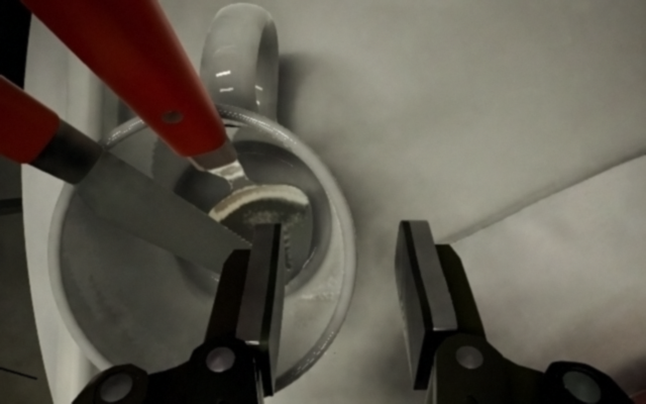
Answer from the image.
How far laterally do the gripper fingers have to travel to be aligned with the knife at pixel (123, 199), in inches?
Something like 2.4 inches to the left.

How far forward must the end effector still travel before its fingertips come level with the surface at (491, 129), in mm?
The surface at (491, 129): 95 millimetres.

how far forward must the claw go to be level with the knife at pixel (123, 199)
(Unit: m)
Roughly 0.009 metres.

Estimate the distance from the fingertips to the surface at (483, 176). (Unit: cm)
About 11.4 centimetres.

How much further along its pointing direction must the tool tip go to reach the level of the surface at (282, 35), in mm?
I'd say 118 millimetres.

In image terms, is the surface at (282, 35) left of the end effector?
Yes.

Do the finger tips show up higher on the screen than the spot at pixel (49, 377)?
Yes.

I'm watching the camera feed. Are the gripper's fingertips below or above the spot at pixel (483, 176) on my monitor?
In the camera image, the gripper's fingertips are below the spot at pixel (483, 176).

